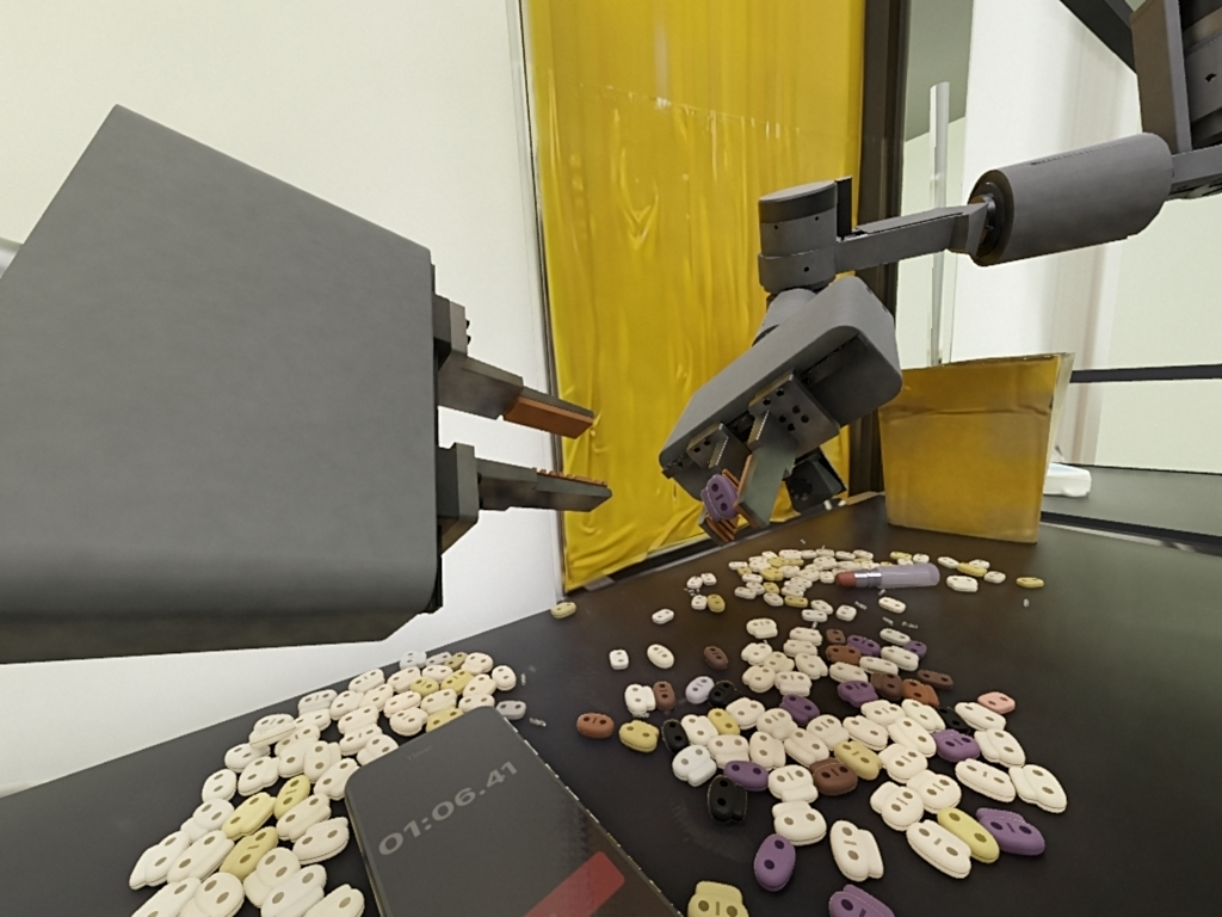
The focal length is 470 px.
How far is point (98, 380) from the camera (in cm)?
9.0
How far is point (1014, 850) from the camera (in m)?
0.17
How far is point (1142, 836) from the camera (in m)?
0.18
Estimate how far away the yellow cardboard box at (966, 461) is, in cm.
50.7
